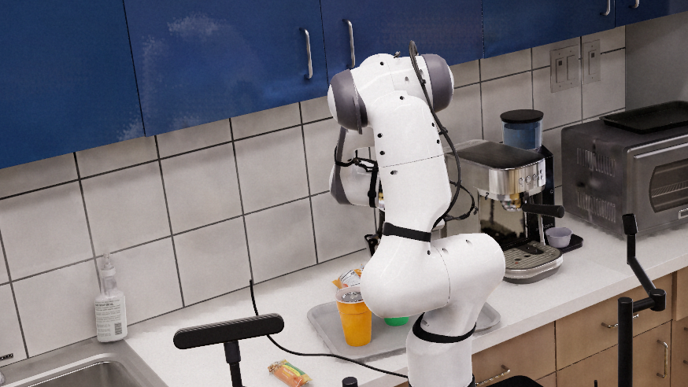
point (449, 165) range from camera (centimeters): 253
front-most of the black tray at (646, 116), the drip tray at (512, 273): drip tray
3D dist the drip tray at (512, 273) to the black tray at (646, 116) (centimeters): 73
